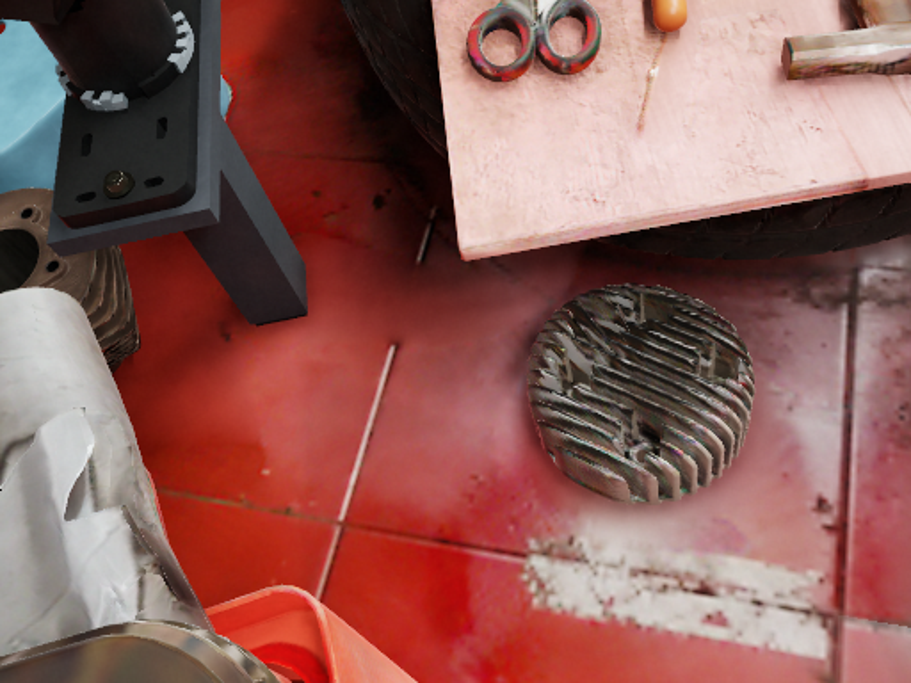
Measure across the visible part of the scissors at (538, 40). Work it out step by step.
True size ≈ 6.7 cm
Endpoints: (466, 40), (600, 40)
Apparent size = 600 - 466 = 134 px
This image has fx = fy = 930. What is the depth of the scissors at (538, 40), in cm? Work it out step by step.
Depth = focal length × true size / apparent size = 930 × 6.7 / 134 = 46.5 cm
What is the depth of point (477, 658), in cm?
54.7
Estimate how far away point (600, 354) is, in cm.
55.9
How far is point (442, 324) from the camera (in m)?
0.67
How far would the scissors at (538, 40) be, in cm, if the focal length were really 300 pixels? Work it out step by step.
Depth = focal length × true size / apparent size = 300 × 6.7 / 134 = 15.0 cm
